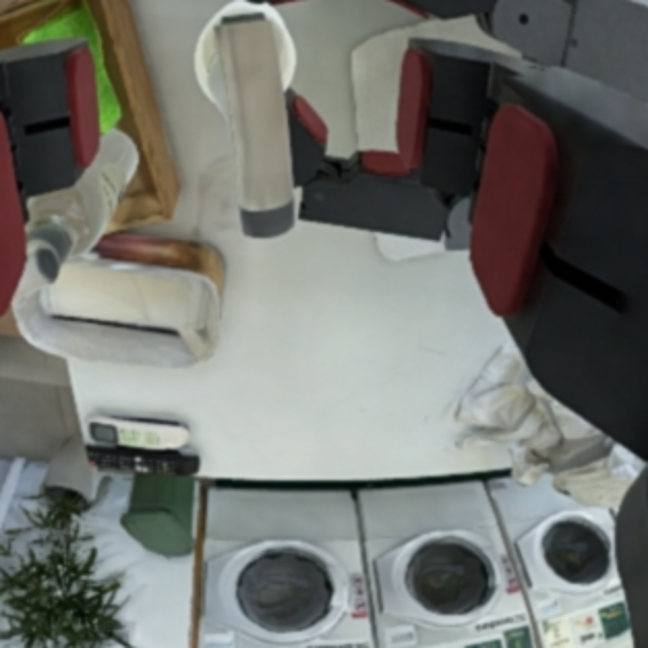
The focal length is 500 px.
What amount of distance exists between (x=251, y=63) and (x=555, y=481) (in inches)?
30.22

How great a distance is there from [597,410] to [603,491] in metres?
0.730

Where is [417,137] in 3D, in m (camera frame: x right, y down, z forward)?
(0.027, -0.050, 0.131)

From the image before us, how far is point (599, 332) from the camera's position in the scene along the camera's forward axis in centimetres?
6.6

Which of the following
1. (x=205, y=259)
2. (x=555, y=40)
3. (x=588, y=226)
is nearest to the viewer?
(x=588, y=226)

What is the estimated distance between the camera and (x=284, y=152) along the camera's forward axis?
164 millimetres

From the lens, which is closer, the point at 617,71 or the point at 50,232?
the point at 617,71

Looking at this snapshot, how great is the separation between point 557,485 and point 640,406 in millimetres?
767

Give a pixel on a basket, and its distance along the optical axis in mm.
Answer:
(162, 253), 485 mm

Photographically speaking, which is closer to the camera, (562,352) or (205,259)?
(562,352)

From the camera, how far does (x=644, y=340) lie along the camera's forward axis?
0.197 ft

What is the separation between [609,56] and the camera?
219mm

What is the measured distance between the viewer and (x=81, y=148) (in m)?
0.119

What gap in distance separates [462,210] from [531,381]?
45.7cm

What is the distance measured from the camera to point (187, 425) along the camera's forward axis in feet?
2.273

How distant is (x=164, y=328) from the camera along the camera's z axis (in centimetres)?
57.6

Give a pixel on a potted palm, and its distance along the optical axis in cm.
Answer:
[79,572], 160.1 cm

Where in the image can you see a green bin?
(154, 522)

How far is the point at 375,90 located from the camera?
0.445 m

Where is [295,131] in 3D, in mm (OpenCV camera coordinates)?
(-15, -104, 259)
